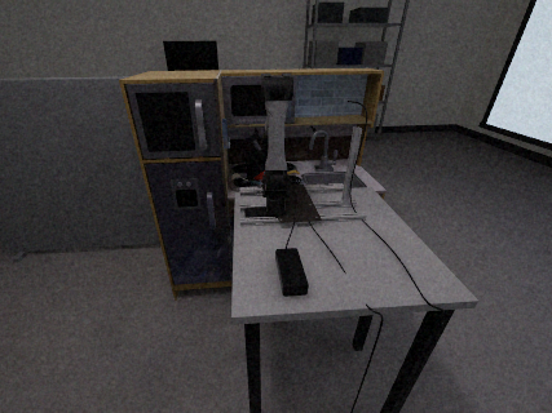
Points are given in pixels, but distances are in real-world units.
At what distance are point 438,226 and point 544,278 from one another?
0.603 meters

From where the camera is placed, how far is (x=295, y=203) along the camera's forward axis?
917mm

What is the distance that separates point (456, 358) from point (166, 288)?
141.4cm

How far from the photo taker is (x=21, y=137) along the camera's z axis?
1.293 meters

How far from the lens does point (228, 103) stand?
113.5cm

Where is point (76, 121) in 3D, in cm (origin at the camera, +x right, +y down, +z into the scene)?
(-100.0, -42.5, 129.5)

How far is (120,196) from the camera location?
60.20 inches

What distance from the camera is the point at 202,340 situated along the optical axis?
1205mm

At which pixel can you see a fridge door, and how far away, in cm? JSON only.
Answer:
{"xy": [185, 183], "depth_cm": 106.0}

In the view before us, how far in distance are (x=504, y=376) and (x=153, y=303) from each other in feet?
5.189

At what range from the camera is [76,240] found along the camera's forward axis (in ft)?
5.369

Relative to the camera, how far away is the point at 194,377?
1067 mm

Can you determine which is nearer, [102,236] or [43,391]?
[43,391]

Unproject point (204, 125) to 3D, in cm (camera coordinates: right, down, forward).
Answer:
(-25.9, -29.3, 96.0)

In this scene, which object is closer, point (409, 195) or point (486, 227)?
point (486, 227)

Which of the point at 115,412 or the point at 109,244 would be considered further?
the point at 109,244

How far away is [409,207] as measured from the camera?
7.474 feet

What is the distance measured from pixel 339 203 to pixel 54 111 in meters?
1.411

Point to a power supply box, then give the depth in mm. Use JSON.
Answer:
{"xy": [299, 282], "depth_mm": 595}

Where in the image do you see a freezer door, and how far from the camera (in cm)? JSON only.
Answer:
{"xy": [173, 121], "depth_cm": 93.7}
